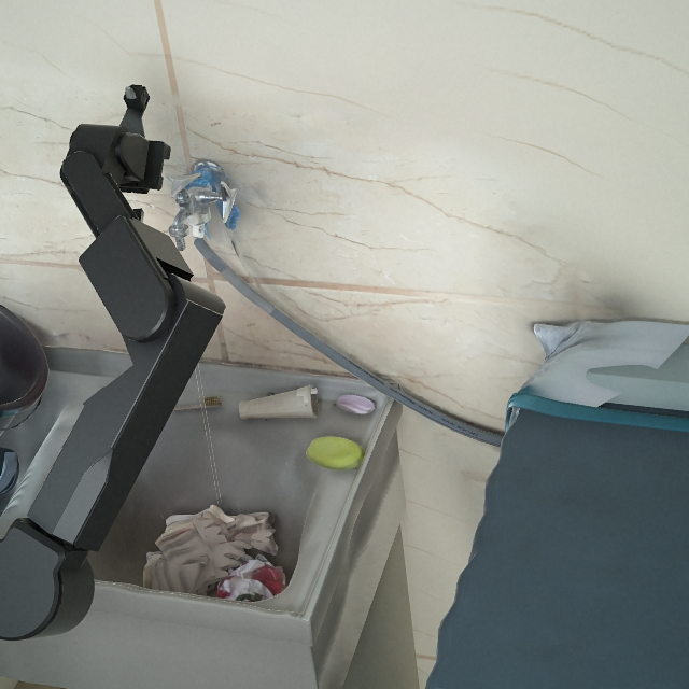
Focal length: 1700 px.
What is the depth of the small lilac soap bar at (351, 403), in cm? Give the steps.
Real size ≈ 6.5 cm
Opposite edges: (336, 399), (374, 409)
Size in pixels = √((374 − 336)² + (409 − 399)²) = 39 px
Depth = focal length × real size ÷ size in pixels = 1700 × 6.5 ÷ 39 = 283.3 cm
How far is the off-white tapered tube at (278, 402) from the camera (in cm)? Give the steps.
Real size ≈ 12.6 cm
Opposite edges: (239, 403), (317, 402)
Size in pixels = √((317 − 239)² + (403 − 402)²) = 78 px
Depth = focal length × real size ÷ size in pixels = 1700 × 12.6 ÷ 78 = 274.6 cm
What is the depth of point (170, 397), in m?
2.01
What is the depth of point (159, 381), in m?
1.99
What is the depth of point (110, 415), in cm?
199.1
